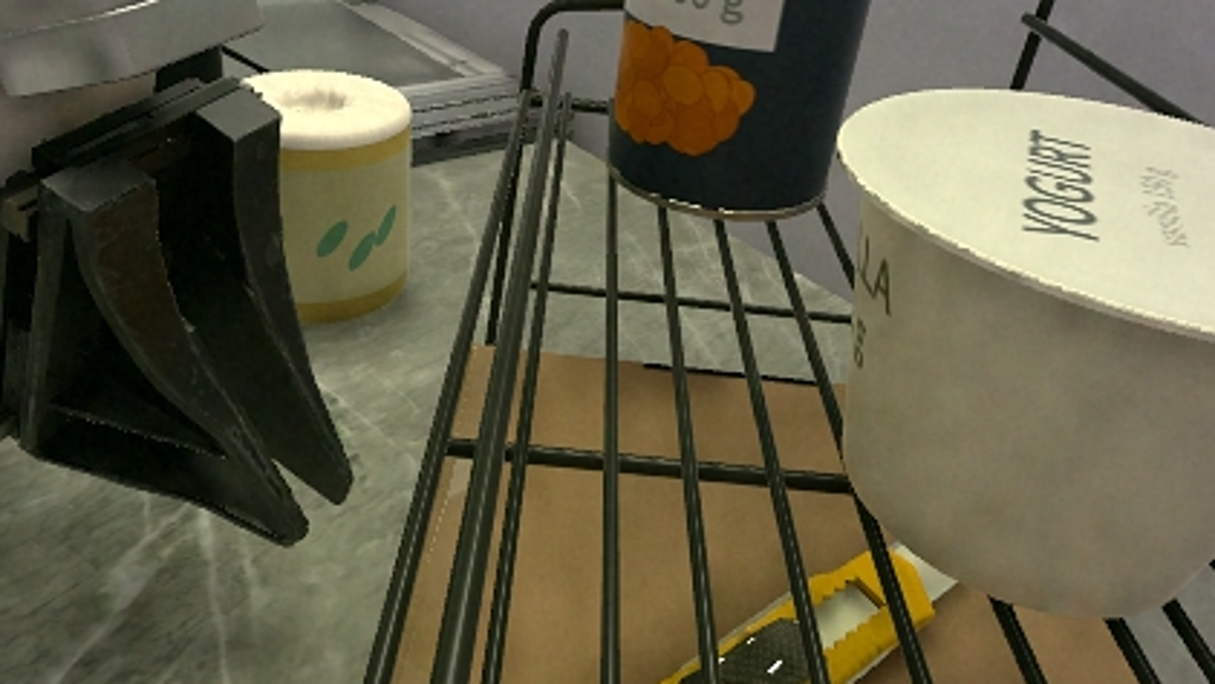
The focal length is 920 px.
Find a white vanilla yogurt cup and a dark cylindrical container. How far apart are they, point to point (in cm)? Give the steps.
White vanilla yogurt cup: pixel (1112, 264), depth ≈ 12.5 cm
Dark cylindrical container: pixel (774, 79), depth ≈ 25.6 cm
Gap in the image plane ≈ 5.8 cm
Depth gap = 25.6 − 12.5 = 13.1 cm
Total distance = √(gap in the image plane² + depth gap²) = √(5.8² + 13.1²) = 14.3 cm
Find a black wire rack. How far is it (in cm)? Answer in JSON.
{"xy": [448, 645], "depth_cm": 11.1}
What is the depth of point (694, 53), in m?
0.257
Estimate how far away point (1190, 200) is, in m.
0.149
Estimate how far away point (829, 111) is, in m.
0.271
